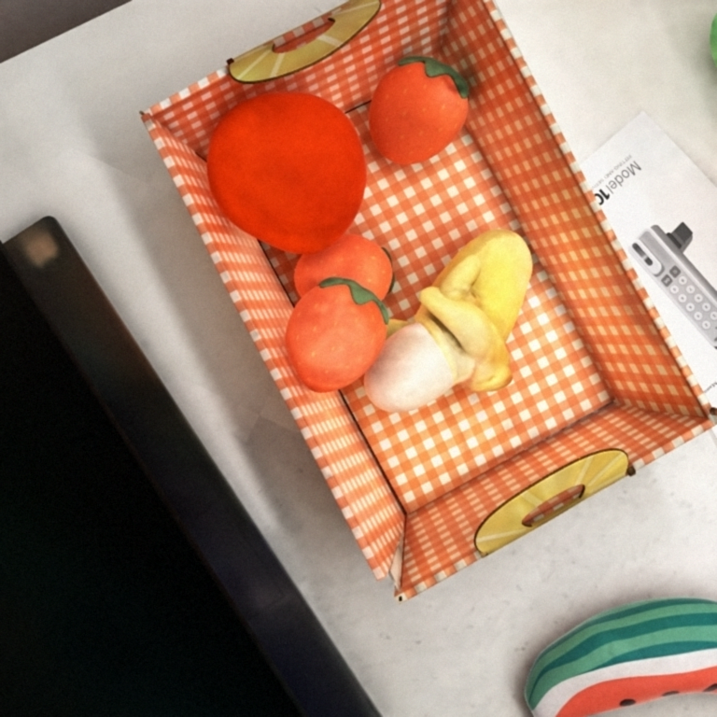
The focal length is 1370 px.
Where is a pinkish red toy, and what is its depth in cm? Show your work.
Position in the image: (338, 351)
Edge pixels: (296, 371), (374, 294)
Apparent size = √((374 − 296)² + (371 − 294)²) = 110 px
Real size ≈ 5.4 cm
Distance from the camera = focal length × real size ÷ apparent size = 1370 × 5.4 ÷ 110 = 67.3 cm
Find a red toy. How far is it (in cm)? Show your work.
Position in the image: (300, 152)
Edge pixels: (213, 130), (361, 204)
Apparent size = √((361 − 213)² + (204 − 130)²) = 165 px
Real size ≈ 8.3 cm
Distance from the camera = focal length × real size ÷ apparent size = 1370 × 8.3 ÷ 165 = 68.9 cm
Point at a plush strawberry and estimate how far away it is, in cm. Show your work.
Position in the image: (398, 130)
Edge pixels: (392, 161), (441, 62)
Apparent size = √((441 − 392)² + (161 − 62)²) = 110 px
Real size ≈ 5.7 cm
Distance from the camera = focal length × real size ÷ apparent size = 1370 × 5.7 ÷ 110 = 71.0 cm
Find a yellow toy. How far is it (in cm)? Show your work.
Position in the image: (413, 357)
Edge pixels: (389, 411), (532, 270)
Apparent size = √((532 − 389)² + (411 − 270)²) = 201 px
Real size ≈ 10.6 cm
Distance from the camera = focal length × real size ÷ apparent size = 1370 × 10.6 ÷ 201 = 72.2 cm
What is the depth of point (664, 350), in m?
0.657
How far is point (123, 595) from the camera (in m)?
0.653
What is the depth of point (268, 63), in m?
0.649
